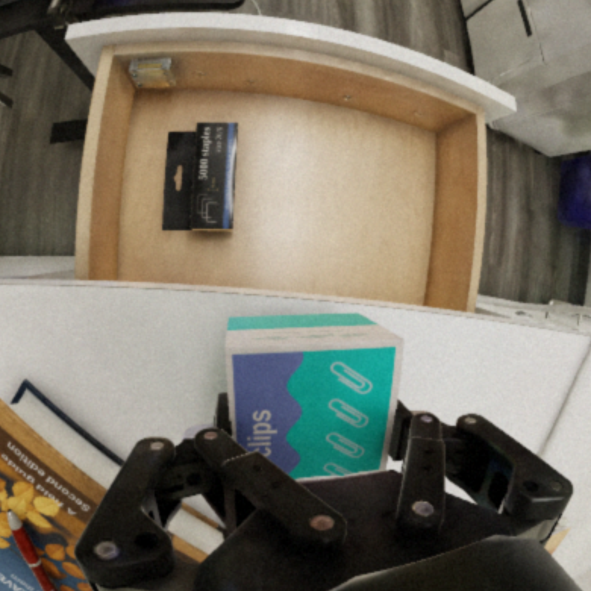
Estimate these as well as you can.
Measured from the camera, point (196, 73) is 284 mm away.
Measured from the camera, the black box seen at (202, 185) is 309 mm away.
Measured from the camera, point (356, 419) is 132 mm away.
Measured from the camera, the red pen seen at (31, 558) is 140 mm away.
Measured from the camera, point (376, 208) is 377 mm away.
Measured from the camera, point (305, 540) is 59 mm away.
